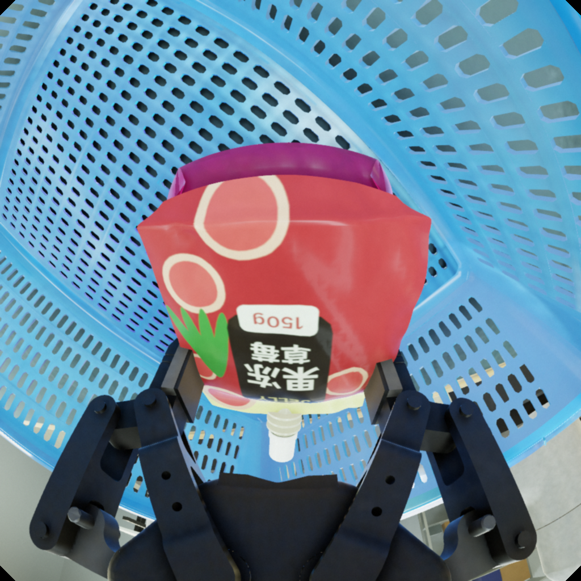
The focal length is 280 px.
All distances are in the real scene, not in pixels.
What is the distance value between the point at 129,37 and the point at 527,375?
19.19 inches

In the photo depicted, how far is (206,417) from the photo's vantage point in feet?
0.718

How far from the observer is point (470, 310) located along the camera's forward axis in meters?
0.129

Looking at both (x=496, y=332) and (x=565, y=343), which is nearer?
(x=565, y=343)

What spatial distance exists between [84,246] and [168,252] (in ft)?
0.337

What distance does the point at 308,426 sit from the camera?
0.567ft

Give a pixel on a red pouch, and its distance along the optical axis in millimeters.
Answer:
[290,318], 81 millimeters

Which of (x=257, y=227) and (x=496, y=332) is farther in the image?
(x=496, y=332)

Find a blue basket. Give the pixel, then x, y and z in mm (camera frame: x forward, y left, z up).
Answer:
[543, 337], at (88, -118, -22)

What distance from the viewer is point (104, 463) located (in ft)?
0.229

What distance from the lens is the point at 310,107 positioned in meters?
0.099

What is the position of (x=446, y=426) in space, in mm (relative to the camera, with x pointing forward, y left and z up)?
(72, -51, -45)

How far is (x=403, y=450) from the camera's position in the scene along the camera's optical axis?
0.059 metres

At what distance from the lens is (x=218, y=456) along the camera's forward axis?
167mm

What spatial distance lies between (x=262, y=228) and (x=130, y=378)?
0.662 ft

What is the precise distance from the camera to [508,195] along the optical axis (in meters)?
0.064

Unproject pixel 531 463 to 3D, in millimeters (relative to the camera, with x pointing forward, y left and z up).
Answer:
(187, -282, -203)

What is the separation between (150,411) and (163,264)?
4.7 centimetres

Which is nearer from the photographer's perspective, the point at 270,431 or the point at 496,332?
the point at 270,431
